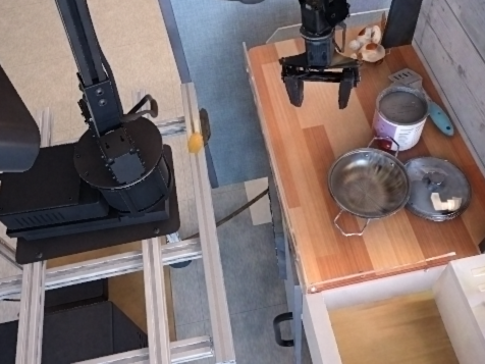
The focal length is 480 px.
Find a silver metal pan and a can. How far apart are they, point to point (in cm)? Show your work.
Silver metal pan: at (388, 180), depth ≈ 59.4 cm
Can: at (394, 114), depth ≈ 59.6 cm
Offset in the image plane ≈ 8.2 cm
Depth offset = 59.6 - 59.4 = 0.2 cm
Straight-line distance = √(offset in the image plane² + depth offset²) = √(8.2² + 0.2²) = 8.2 cm
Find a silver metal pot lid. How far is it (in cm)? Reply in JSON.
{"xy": [451, 193], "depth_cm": 57.0}
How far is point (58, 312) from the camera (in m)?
0.634
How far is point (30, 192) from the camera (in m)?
0.554
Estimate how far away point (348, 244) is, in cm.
55.9
